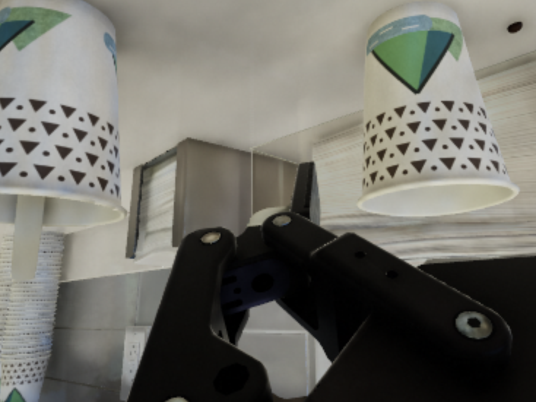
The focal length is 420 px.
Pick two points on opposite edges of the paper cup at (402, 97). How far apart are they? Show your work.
Actual size: about 13.1 cm
Edges: (374, 20), (444, 214)
Size in the image = sqrt((444 - 374)^2 + (214 - 20)^2) = 206 px
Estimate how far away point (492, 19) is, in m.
0.264
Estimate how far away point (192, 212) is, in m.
0.412
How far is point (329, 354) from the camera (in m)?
0.104
